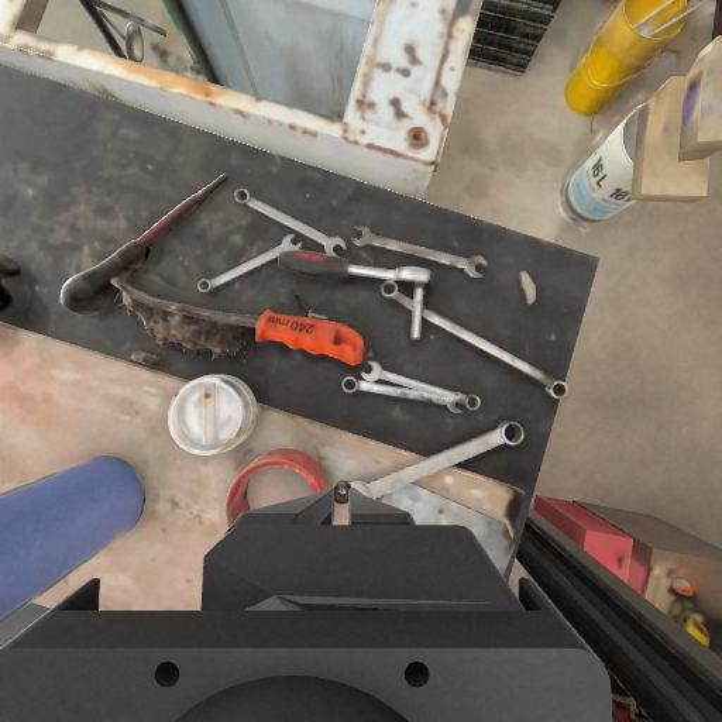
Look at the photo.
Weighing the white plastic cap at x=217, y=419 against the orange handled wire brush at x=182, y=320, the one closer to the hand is the white plastic cap.
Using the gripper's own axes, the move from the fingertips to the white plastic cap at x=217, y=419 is 11.2 cm left, 3.4 cm up and 5.8 cm forward.
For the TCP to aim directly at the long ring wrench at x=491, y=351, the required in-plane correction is 13.6 cm right and 9.4 cm up.
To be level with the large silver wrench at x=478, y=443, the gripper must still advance 7.3 cm.
